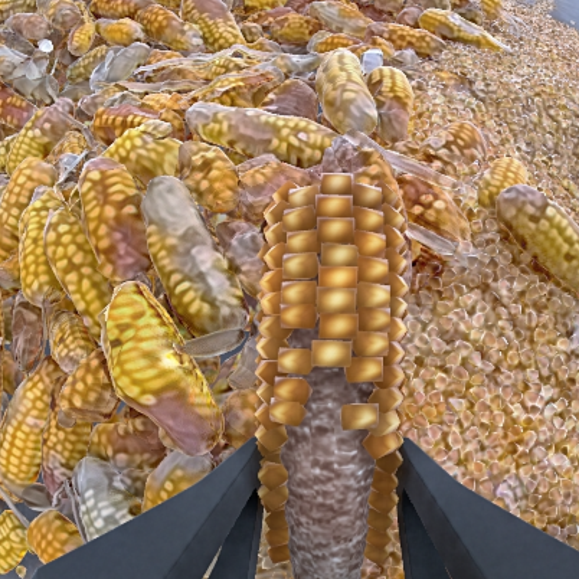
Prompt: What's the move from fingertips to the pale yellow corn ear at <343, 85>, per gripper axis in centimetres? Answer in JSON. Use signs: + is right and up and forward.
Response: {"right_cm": 0.7, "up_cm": 11.9, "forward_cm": 17.2}

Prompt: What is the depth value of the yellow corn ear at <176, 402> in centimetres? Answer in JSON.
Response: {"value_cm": 15.9}

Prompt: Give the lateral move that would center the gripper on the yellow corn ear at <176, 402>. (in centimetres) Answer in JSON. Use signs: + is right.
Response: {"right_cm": -6.2}

